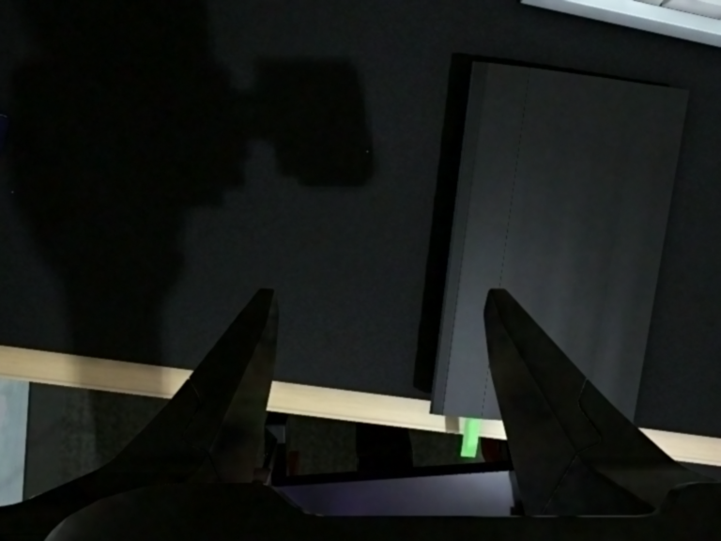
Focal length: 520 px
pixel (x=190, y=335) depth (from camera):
35.3 cm.
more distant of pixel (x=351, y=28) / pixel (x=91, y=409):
Pixel (x=91, y=409).
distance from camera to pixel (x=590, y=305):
32.9 cm.
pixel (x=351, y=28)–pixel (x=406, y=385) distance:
23.6 cm.
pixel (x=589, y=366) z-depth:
33.4 cm.
